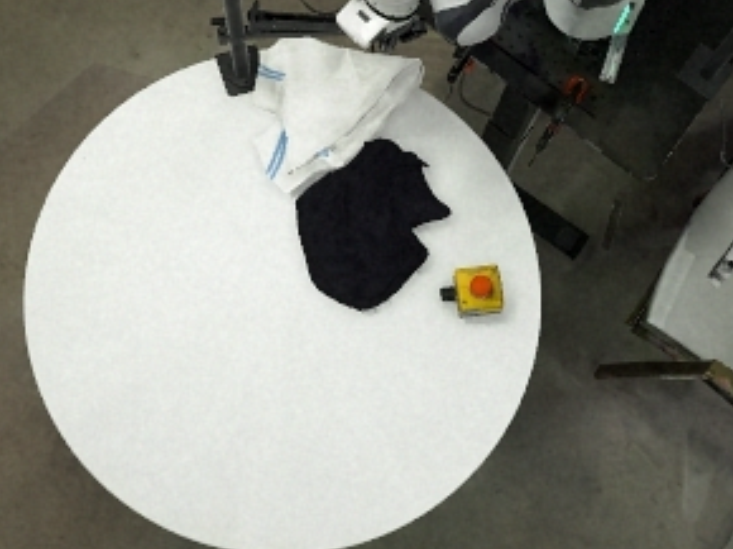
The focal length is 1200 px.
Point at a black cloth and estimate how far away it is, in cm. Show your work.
Location: (345, 208)
Edges: (323, 177), (416, 270)
Size in the image = sqrt((416 - 323)^2 + (270 - 177)^2) = 132 px
Actual size ≈ 23.3 cm
Distance from the camera = focal length * actual size / size in the image = 1200 * 23.3 / 132 = 211.8 cm
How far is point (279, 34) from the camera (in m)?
2.00
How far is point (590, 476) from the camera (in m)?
2.79
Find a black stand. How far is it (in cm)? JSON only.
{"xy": [238, 56], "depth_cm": 205.7}
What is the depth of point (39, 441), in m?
2.69
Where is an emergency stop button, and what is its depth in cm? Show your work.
Location: (471, 289)
Edges: (440, 295), (502, 288)
Size in the image = sqrt((502 - 440)^2 + (295 - 288)^2) = 62 px
Actual size ≈ 11.1 cm
Distance from the camera = focal length * actual size / size in the image = 1200 * 11.1 / 62 = 214.8 cm
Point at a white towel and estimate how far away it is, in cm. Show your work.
Location: (312, 115)
Edges: (327, 171), (342, 48)
Size in the image = sqrt((342 - 327)^2 + (171 - 48)^2) = 124 px
Actual size ≈ 23.3 cm
Distance from the camera = focal length * actual size / size in the image = 1200 * 23.3 / 124 = 225.5 cm
